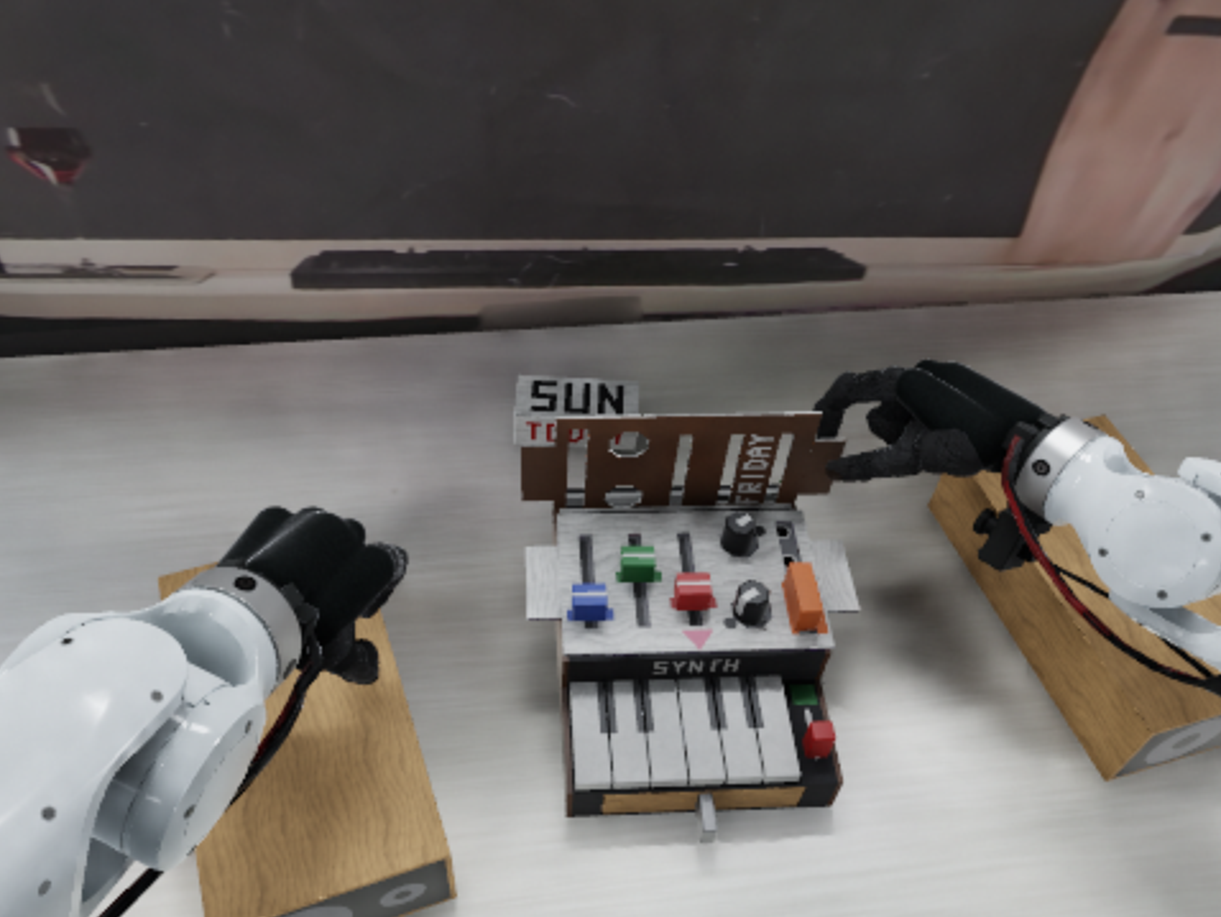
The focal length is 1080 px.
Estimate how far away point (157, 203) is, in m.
0.976
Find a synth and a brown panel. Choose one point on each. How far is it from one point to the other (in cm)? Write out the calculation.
Synth: at (655, 731), depth ≈ 75.6 cm
Brown panel: at (808, 455), depth ≈ 81.9 cm
Gap in the image plane ≈ 22.8 cm
Depth gap = 81.9 − 75.6 = 6.3 cm
Distance = √(gap in the image plane² + depth gap²) = √(22.8² + 6.3²) = 23.7 cm
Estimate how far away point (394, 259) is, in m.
1.060
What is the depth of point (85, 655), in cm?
41.5
